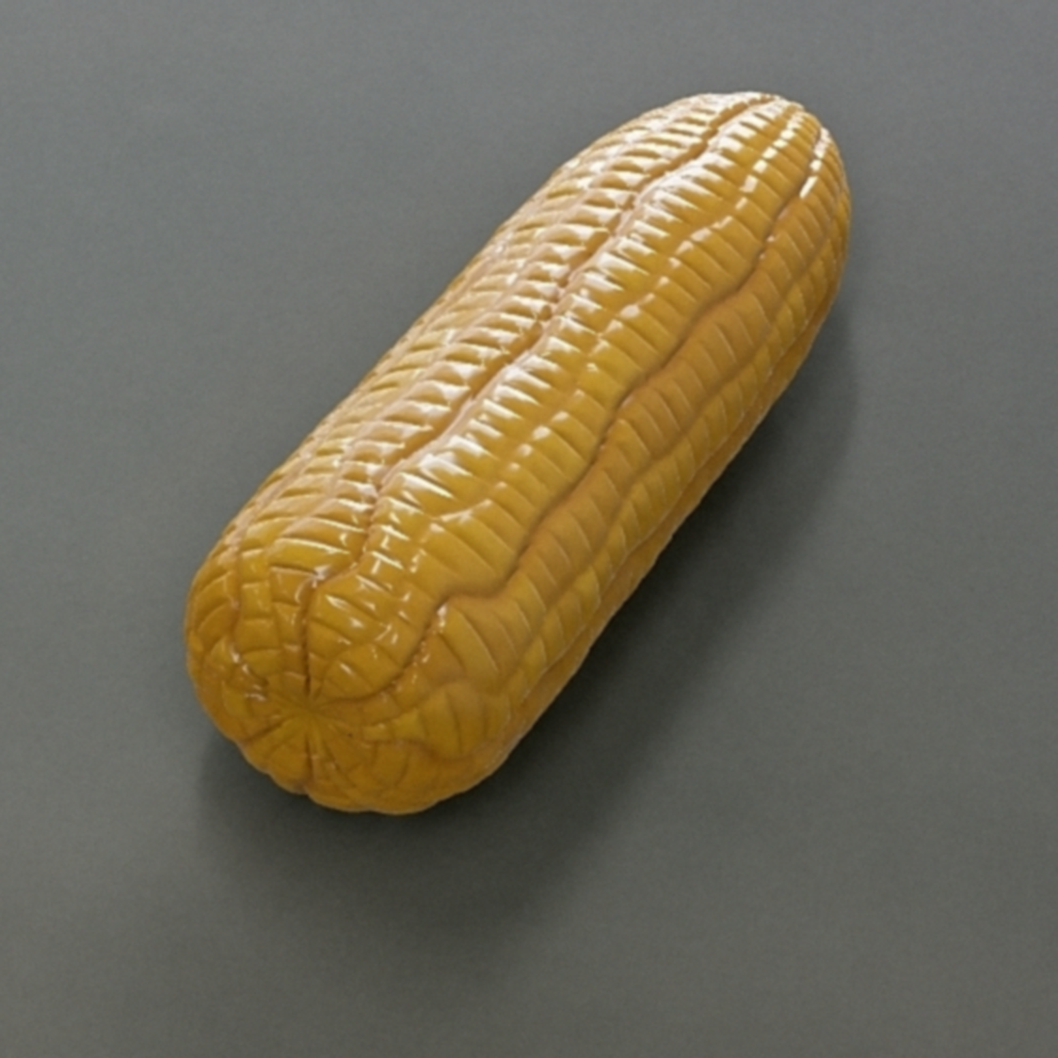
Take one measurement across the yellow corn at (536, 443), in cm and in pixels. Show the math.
Real size ≈ 4.3 cm
Opposite edges: (402, 335), (664, 546)
Size in the image = √((664 − 402)² + (546 − 335)²) = 336 px
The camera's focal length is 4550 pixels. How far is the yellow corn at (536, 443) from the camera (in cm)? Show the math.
Depth = focal length × real size / size in the image = 4550 × 4.3 / 336 = 58.2 cm
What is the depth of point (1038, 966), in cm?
57.0
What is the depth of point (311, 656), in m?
0.54
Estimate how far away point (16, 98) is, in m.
0.65
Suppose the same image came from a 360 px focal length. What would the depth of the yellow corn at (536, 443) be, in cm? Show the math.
Depth = focal length × real size / size in the image = 360 × 4.3 / 336 = 4.6 cm
